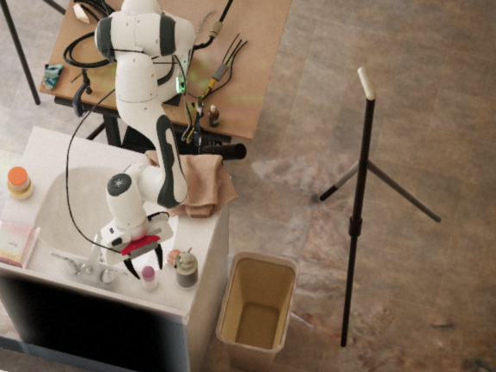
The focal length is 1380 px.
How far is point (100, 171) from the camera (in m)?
4.076
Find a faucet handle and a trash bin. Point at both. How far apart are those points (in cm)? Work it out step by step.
Faucet handle: pixel (72, 269), depth ~ 390.0 cm
Trash bin: pixel (250, 318), depth ~ 480.6 cm
Difference in the image plane ~ 56.4 cm
Depth difference = 480.6 - 390.0 = 90.6 cm
Total distance = sqrt(difference in the image plane**2 + depth difference**2) = sqrt(56.4**2 + 90.6**2) = 106.7 cm
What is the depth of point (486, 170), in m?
5.013
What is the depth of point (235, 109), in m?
4.186
